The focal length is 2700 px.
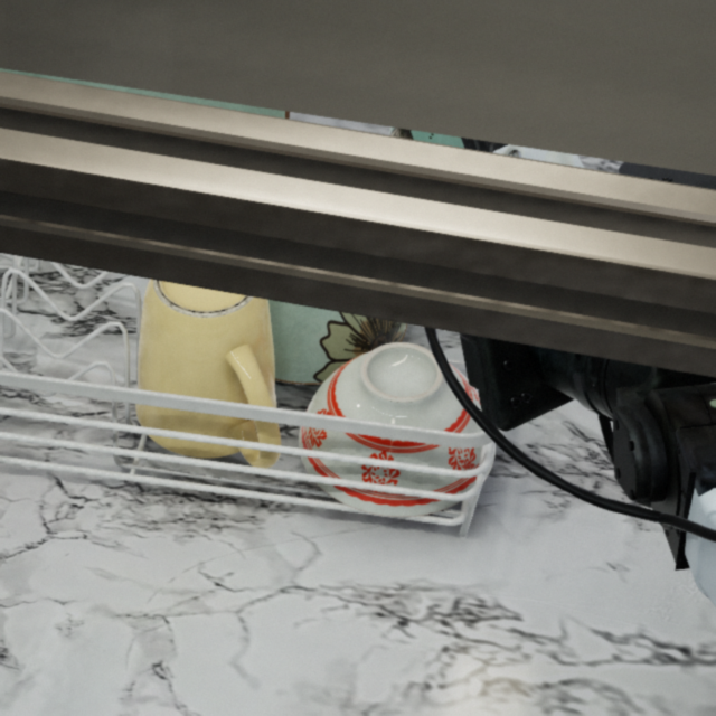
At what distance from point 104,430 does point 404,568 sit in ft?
0.678

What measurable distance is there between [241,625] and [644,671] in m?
0.226

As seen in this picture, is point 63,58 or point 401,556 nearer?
point 63,58

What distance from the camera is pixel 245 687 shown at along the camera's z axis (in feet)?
4.856

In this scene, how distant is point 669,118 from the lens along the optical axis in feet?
2.119

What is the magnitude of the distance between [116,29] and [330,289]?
0.339ft

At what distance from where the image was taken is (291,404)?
163.4 centimetres

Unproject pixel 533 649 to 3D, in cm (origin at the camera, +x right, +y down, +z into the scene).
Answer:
(9.7, 16.2, 150.4)

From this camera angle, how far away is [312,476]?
1516 mm

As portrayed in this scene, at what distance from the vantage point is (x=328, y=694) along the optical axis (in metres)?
1.478

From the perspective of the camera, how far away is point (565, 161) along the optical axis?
1220mm

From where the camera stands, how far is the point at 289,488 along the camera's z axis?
154.9 centimetres

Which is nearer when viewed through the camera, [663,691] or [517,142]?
[517,142]

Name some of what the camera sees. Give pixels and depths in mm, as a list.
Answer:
- white wire dish rack (387, 429): 1459 mm

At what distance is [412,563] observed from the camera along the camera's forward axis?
1.546 metres

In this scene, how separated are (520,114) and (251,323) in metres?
0.865

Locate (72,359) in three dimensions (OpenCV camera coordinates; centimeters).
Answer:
(-17.5, 0.1, 165.6)

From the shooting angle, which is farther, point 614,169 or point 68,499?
point 614,169
